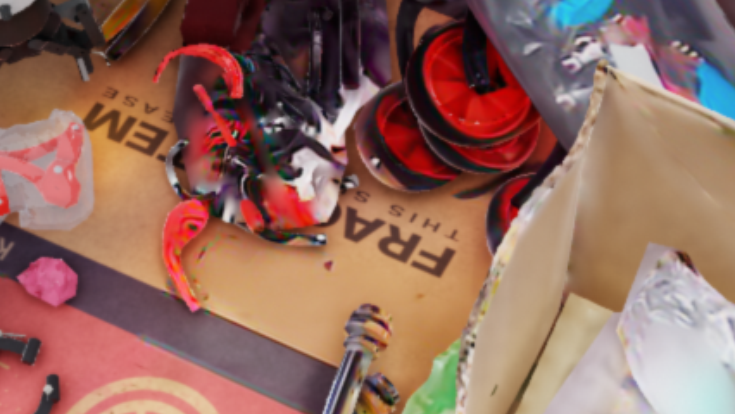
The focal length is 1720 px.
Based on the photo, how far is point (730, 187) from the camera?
137.4 cm

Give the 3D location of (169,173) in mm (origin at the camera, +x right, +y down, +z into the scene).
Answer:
(-200, -34, 1733)

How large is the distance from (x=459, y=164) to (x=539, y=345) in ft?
0.676

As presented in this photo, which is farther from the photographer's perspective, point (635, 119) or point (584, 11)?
point (584, 11)

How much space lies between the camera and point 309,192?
1.680 m

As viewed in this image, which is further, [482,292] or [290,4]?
[290,4]

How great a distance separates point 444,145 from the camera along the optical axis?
1.690m

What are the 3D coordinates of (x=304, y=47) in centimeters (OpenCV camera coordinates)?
(-6.5, -16.4, 176.2)

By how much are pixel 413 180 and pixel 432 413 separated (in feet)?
0.969

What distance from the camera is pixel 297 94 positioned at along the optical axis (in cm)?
173.9

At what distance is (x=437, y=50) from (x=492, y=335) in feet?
1.263

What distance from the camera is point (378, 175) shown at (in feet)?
5.579

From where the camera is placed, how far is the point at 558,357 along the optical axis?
4.949ft

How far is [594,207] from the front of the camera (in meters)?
1.495

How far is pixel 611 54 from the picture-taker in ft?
5.434

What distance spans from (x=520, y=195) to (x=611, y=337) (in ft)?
0.797

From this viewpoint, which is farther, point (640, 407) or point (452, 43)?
point (452, 43)
